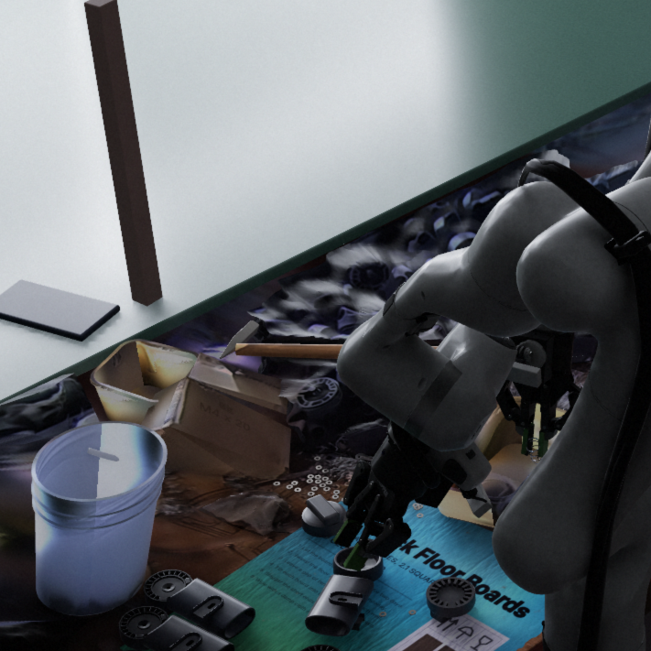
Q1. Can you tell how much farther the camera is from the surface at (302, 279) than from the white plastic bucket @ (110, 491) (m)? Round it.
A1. around 0.5 m

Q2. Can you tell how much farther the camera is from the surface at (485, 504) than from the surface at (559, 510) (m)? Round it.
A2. around 0.4 m

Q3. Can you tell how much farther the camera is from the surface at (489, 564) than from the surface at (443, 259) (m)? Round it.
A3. around 0.5 m

